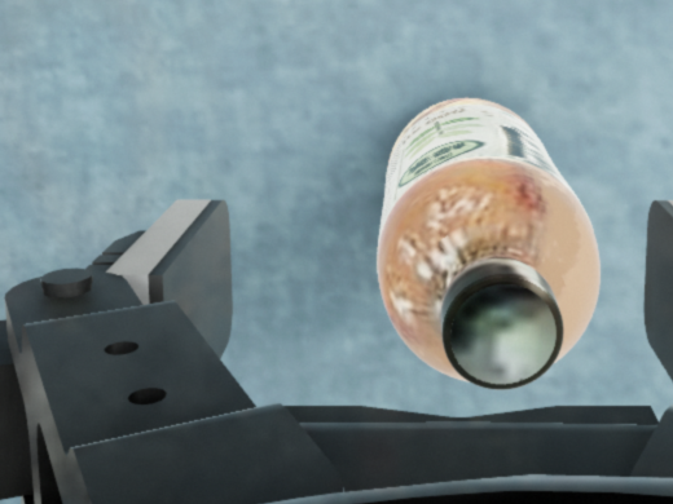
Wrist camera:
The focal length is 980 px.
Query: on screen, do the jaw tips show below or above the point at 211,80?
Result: Below
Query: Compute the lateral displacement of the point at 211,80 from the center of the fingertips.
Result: Left by 4 inches
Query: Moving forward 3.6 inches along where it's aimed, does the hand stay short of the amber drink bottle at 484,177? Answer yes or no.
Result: Yes
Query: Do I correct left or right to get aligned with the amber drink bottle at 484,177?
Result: Right
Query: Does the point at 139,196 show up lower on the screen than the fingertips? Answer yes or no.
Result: No
